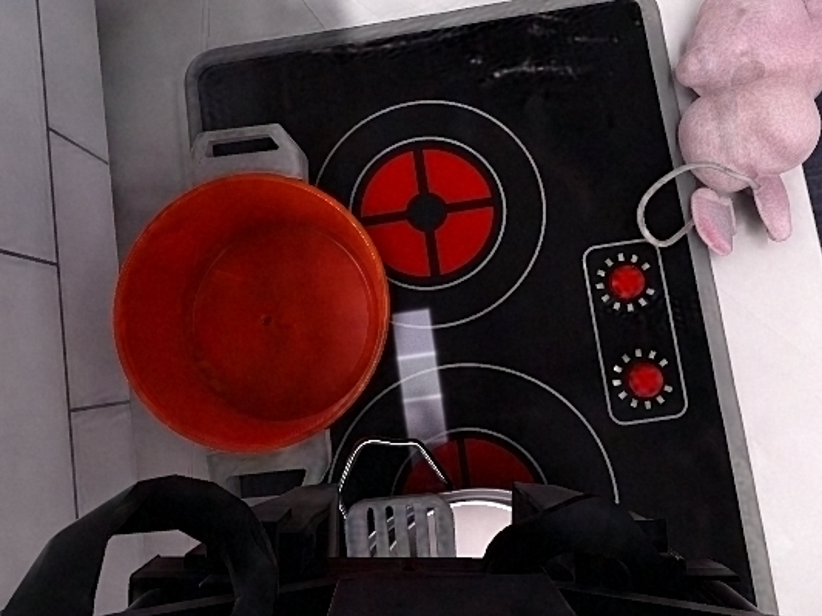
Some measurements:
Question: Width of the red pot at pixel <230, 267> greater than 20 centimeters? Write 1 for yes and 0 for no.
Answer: 0

